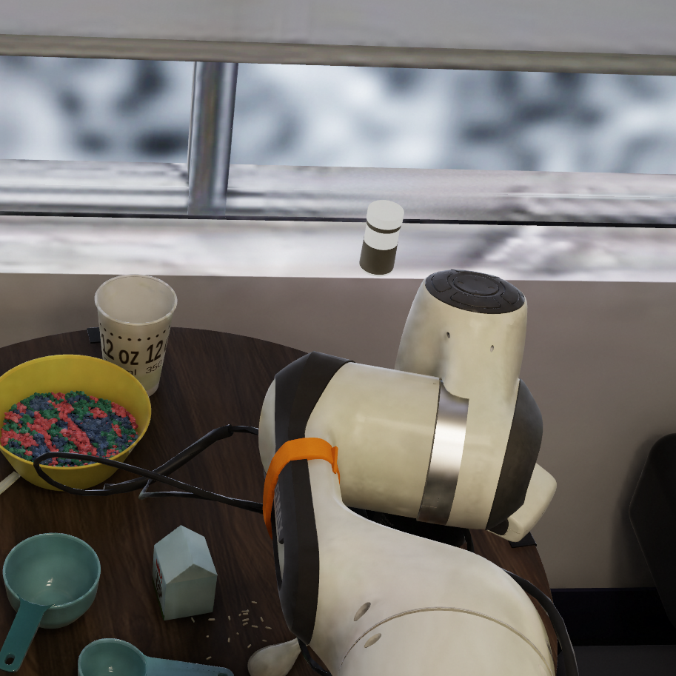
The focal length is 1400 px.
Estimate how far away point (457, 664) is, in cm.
64.6
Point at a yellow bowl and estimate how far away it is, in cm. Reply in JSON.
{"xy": [27, 383], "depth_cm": 152.6}
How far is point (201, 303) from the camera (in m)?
2.131
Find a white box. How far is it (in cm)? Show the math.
Position in the image: (184, 574)
Edges: (171, 532), (195, 615)
Span in the image = √((195 - 171)² + (615 - 532)²) = 86 px
Actual span ≈ 8.4 cm
Distance from the camera = focal length · actual span / span in the image = 1400 · 8.4 / 86 = 136.7 cm
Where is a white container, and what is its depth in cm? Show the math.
Position in the image: (122, 319)
Edges: (99, 324), (167, 340)
Span in the image = √((167 - 99)² + (340 - 324)²) = 70 px
Actual span ≈ 7.8 cm
Distance from the camera = focal length · actual span / span in the image = 1400 · 7.8 / 70 = 156.0 cm
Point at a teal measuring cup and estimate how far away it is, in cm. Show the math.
Position in the image: (43, 585)
Edges: (9, 601), (90, 607)
Span in the image = √((90 - 9)² + (607 - 601)²) = 81 px
Actual span ≈ 7.5 cm
Distance from the camera = focal length · actual span / span in the image = 1400 · 7.5 / 81 = 129.6 cm
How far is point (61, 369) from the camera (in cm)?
153.9
